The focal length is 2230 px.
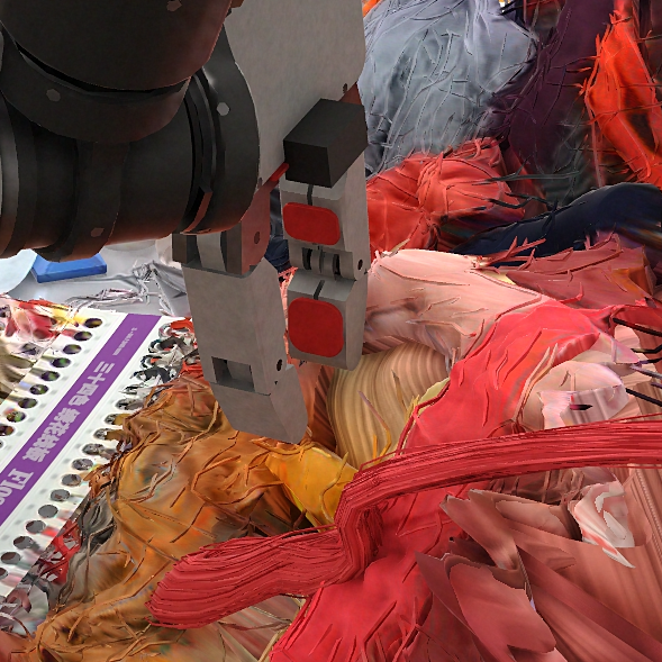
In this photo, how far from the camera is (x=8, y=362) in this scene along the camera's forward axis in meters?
1.29

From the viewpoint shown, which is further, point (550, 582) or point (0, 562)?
point (0, 562)

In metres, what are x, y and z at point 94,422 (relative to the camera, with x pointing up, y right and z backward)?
(-0.050, -0.131, -1.234)

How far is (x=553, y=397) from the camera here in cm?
104.5

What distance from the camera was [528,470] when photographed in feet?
3.29

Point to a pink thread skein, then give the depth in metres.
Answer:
[184,589], 1.088 metres

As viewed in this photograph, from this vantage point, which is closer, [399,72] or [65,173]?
[65,173]

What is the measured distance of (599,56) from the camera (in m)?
1.36

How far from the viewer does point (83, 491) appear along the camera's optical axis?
1187 mm

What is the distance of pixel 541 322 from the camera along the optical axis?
1111mm

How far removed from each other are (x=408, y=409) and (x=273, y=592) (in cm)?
12.8

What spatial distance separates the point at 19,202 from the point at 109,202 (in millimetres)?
34

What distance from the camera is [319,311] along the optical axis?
114.5 centimetres

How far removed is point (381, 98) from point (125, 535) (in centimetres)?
42.2

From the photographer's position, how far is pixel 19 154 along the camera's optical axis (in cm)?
78.8

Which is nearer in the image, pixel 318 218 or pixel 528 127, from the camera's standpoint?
pixel 318 218

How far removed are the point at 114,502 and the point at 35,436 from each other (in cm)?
10.4

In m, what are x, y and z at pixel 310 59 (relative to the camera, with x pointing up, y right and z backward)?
(0.127, -0.009, -1.040)
